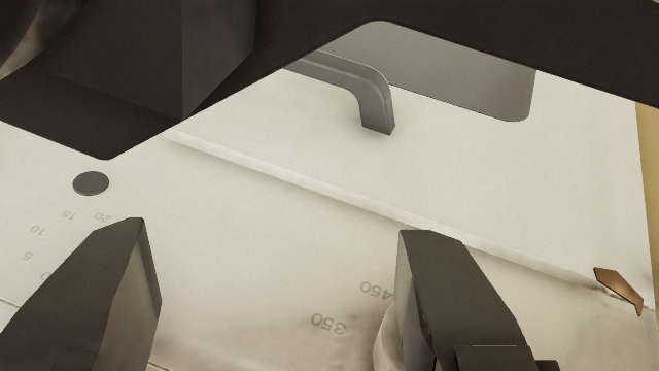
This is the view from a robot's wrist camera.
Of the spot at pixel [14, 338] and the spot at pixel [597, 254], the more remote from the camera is the spot at pixel [597, 254].
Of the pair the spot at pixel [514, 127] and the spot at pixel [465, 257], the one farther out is the spot at pixel [514, 127].
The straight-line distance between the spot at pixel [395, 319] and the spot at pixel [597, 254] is 3.4 inches.
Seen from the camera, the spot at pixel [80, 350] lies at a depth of 3.6 inches.
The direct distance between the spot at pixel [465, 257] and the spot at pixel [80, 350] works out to 2.8 inches.
